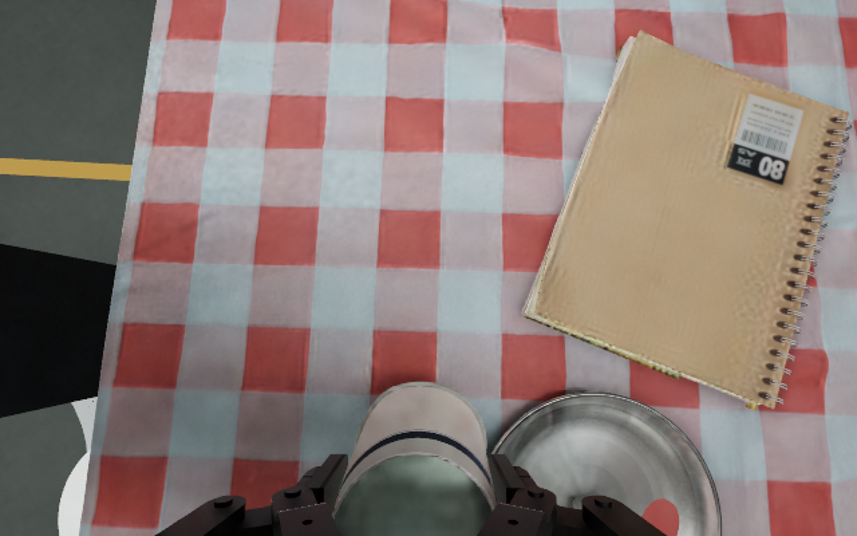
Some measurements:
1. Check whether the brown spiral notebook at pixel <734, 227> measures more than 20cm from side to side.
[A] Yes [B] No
[B]
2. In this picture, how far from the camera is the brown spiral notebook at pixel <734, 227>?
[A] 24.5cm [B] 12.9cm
[A]
